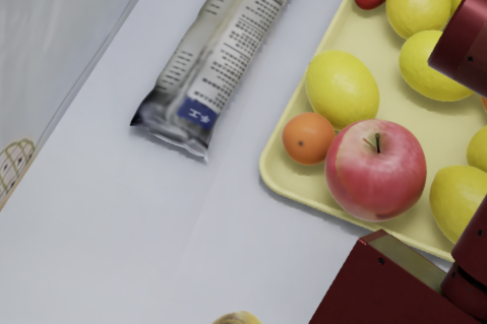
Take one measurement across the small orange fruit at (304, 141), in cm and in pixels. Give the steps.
True size ~ 4.4 cm
Opposite edges: (296, 162), (317, 113)
Size in pixels = sqrt((317 - 296)**2 + (162 - 113)**2) = 53 px
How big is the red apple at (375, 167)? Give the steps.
True size ~ 8.2 cm
Opposite edges: (375, 118), (375, 221)
Size in pixels = 221 - 118 = 103 px
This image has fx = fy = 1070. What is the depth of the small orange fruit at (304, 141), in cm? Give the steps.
Depth = focal length * true size / size in pixels = 1070 * 4.4 / 53 = 88.8 cm
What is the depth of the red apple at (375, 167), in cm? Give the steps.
Depth = focal length * true size / size in pixels = 1070 * 8.2 / 103 = 85.2 cm
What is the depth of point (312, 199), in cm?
89.4
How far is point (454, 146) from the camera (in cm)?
93.0
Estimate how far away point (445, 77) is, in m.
0.921
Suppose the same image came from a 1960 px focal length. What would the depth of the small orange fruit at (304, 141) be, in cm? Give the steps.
Depth = focal length * true size / size in pixels = 1960 * 4.4 / 53 = 162.7 cm
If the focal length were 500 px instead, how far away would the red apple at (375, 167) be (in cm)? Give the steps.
Depth = focal length * true size / size in pixels = 500 * 8.2 / 103 = 39.8 cm
